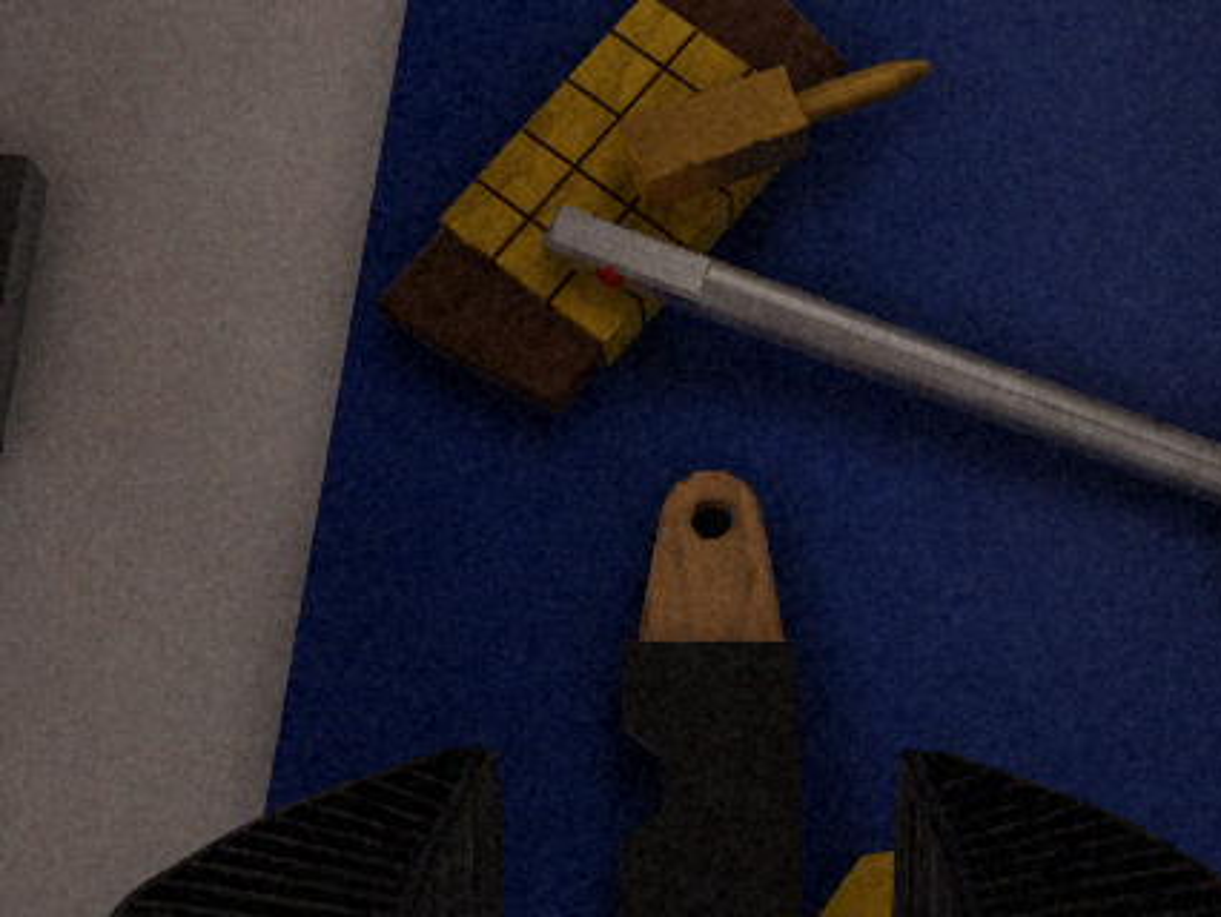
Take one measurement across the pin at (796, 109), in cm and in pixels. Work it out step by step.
Physical size ≈ 4.5 cm
Endpoints: (628, 167), (928, 65)
Size in pixels = √((928 − 628)² + (167 − 65)²) = 317 px
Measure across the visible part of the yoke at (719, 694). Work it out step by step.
Physical size ≈ 2.2 cm
Endpoints: (622, 694), (796, 694)
Size in pixels = 796 − 622 = 174 px
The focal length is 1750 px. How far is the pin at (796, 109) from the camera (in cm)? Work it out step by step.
Depth = focal length × physical size ÷ size in pixels = 1750 × 4.5 ÷ 317 = 24.8 cm
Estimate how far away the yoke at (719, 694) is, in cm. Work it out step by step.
Depth = focal length × physical size ÷ size in pixels = 1750 × 2.2 ÷ 174 = 22.1 cm
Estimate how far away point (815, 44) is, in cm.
25.4
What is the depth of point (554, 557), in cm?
24.0
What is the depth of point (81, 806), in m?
0.233
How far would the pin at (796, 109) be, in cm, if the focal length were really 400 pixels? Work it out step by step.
Depth = focal length × physical size ÷ size in pixels = 400 × 4.5 ÷ 317 = 5.7 cm
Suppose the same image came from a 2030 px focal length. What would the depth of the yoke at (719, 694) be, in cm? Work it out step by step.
Depth = focal length × physical size ÷ size in pixels = 2030 × 2.2 ÷ 174 = 25.7 cm
